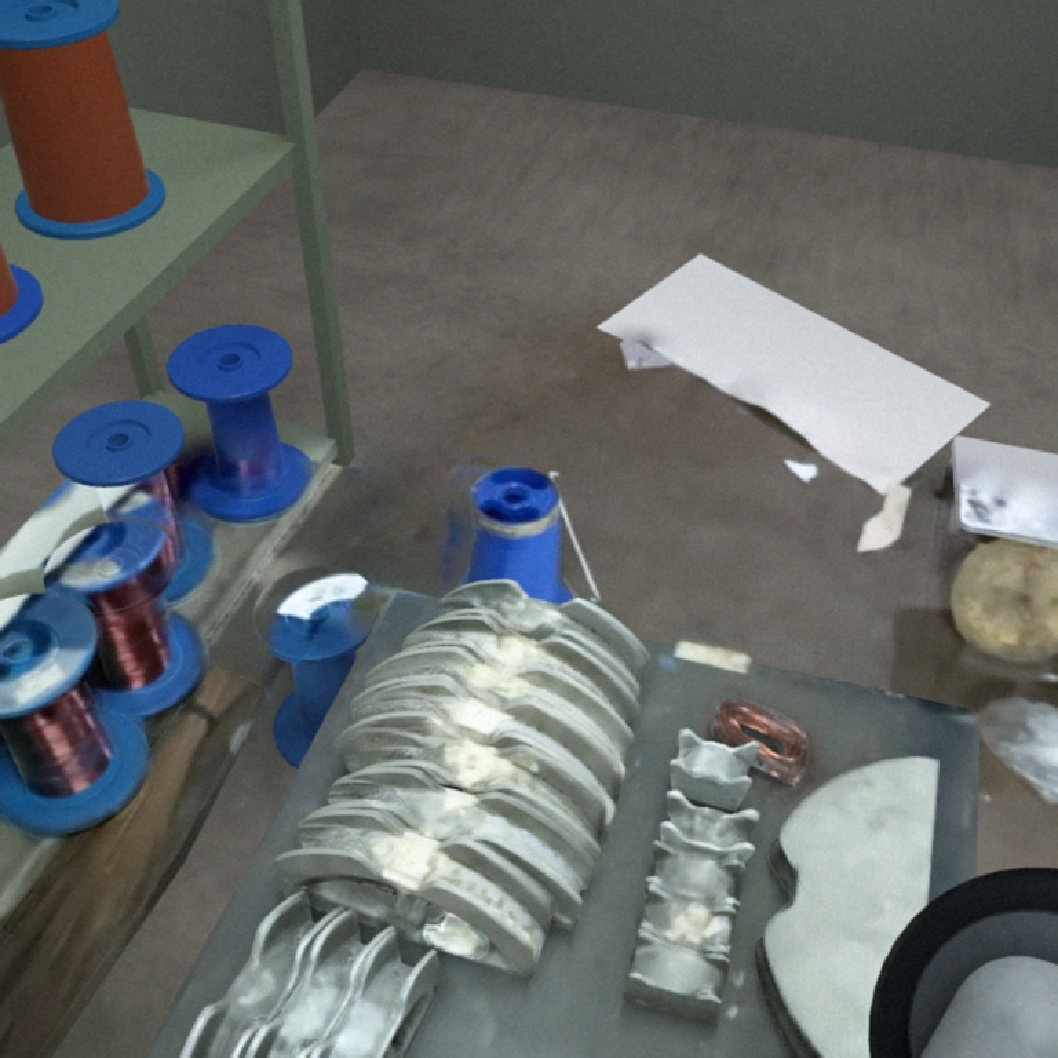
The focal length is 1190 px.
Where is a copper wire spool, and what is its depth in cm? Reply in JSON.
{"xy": [73, 769], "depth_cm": 172.8}
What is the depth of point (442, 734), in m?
0.74
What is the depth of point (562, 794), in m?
0.74
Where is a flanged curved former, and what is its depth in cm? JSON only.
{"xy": [554, 682], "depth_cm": 78.1}
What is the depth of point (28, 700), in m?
1.56
